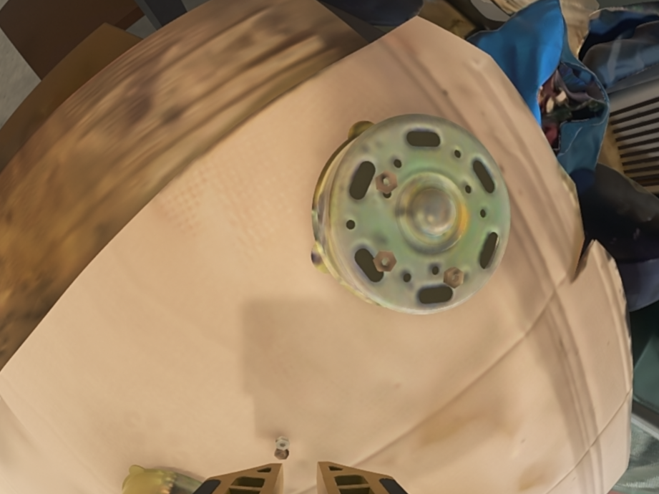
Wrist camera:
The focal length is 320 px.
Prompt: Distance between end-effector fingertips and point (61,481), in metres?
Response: Approximately 0.207 m.

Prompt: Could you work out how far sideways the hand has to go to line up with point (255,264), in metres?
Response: 0.020 m to the left.

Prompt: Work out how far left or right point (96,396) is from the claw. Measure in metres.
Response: 0.118 m to the left.

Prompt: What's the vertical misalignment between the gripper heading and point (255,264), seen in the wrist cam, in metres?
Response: 0.092 m up.

